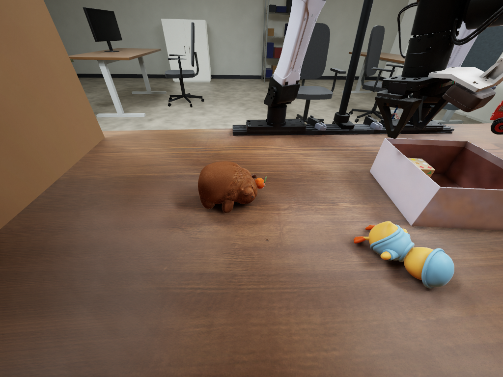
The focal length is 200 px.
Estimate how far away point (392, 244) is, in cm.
29.5
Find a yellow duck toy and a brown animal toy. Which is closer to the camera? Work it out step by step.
Yellow duck toy: at (435, 263), depth: about 26.0 cm
Brown animal toy: at (225, 175), depth: about 35.9 cm
Depths: 26.0 < 35.9
Closer to the camera: yellow duck toy
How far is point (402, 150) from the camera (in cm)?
48.0
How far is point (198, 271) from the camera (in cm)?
29.6
